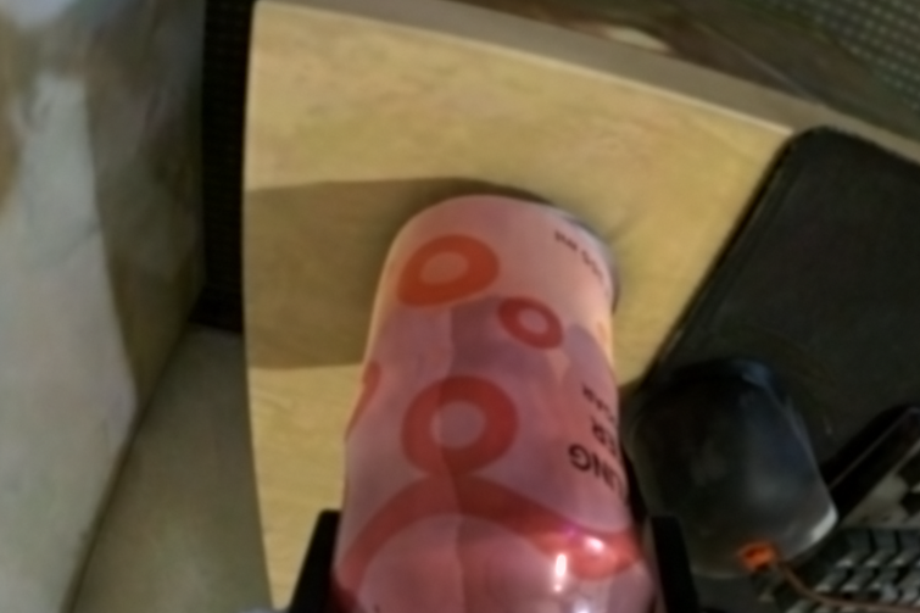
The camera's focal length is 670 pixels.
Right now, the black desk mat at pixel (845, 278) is 13.3 cm from the gripper tips.
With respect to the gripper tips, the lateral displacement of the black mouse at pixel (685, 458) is 5.7 cm right.
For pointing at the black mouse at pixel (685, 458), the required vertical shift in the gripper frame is down.
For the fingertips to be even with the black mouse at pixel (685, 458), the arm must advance 6.2 cm.
